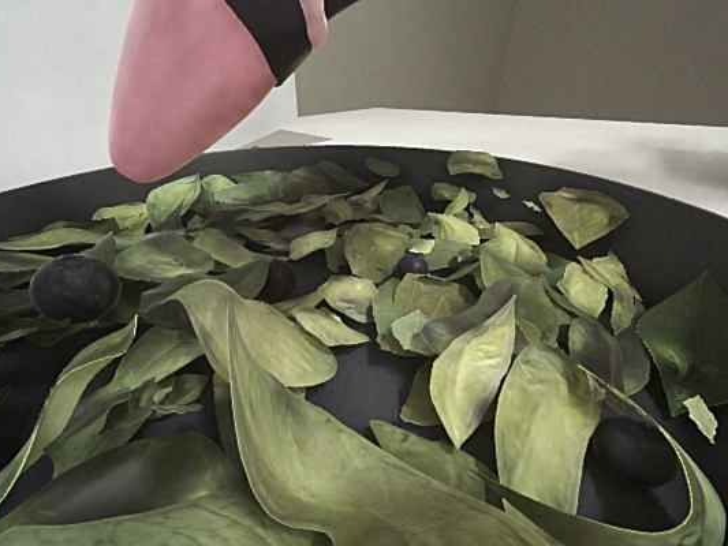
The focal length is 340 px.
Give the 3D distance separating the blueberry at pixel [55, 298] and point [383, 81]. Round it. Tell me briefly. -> It's about 1.44 meters.
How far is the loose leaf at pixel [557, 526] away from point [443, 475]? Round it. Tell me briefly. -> It's about 0.02 meters.
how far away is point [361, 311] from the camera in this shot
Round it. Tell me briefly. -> That's 0.10 meters.
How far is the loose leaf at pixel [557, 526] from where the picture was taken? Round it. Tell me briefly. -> It's roughly 0.05 meters from the lens.
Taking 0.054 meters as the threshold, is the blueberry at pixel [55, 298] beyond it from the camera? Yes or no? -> Yes
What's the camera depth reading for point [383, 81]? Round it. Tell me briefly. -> Somewhere near 1.30 meters.
